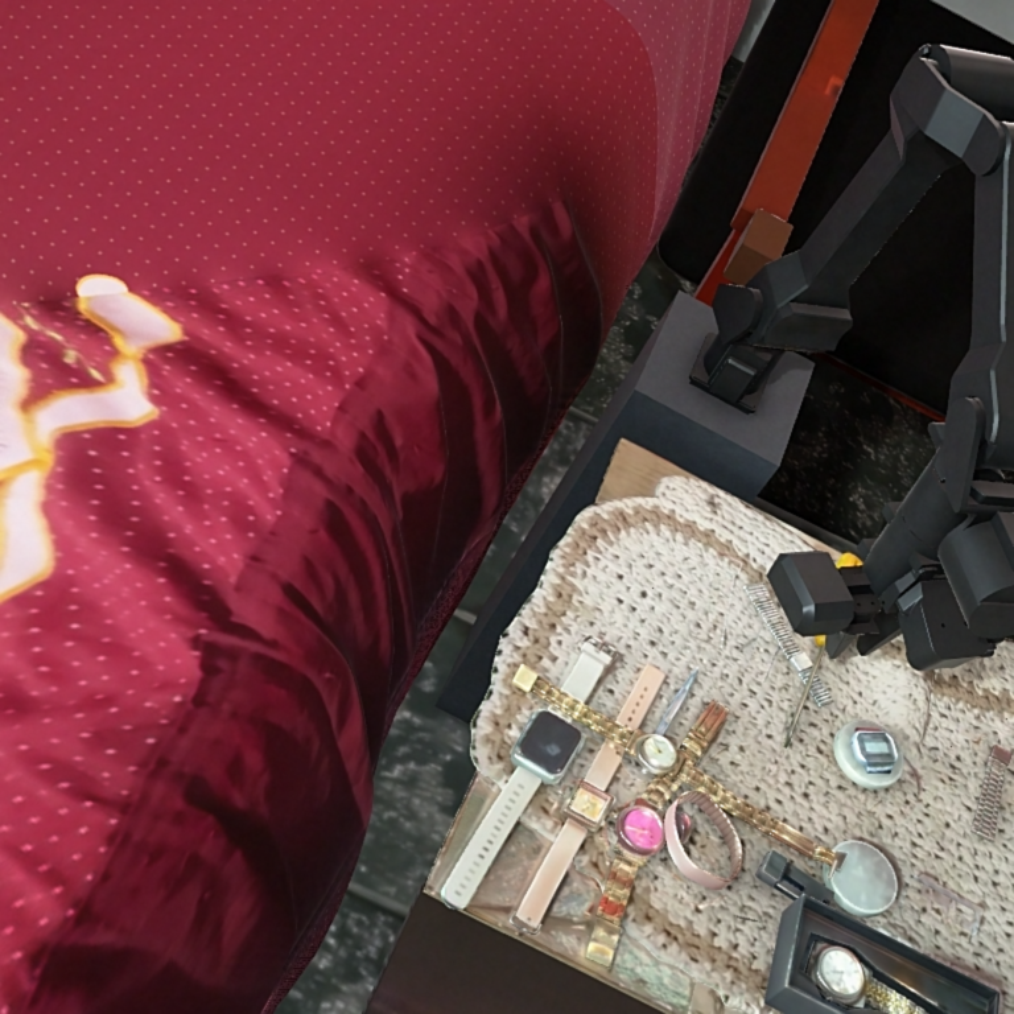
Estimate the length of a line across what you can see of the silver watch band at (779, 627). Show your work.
Actual span ≈ 8.6 cm
Opposite edges: (752, 584), (809, 674)
Apparent span = √((809 − 752)² + (674 − 584)²) = 107 px
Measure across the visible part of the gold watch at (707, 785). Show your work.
Actual span ≈ 27.2 cm
Opposite edges: (514, 675), (842, 863)
Apparent span = √((842 − 514)² + (863 − 675)²) = 378 px
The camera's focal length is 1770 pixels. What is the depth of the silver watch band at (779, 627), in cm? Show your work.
Distance = focal length × actual span ÷ apparent span = 1770 × 8.6 ÷ 107 = 142.3 cm
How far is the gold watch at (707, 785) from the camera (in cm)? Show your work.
Distance = focal length × actual span ÷ apparent span = 1770 × 27.2 ÷ 378 = 127.4 cm
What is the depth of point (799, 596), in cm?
124.2
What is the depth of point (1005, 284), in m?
1.161
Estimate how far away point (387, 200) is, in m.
1.355
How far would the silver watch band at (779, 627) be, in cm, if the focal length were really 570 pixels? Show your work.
Distance = focal length × actual span ÷ apparent span = 570 × 8.6 ÷ 107 = 45.8 cm
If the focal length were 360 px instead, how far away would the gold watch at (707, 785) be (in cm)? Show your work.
Distance = focal length × actual span ÷ apparent span = 360 × 27.2 ÷ 378 = 25.9 cm
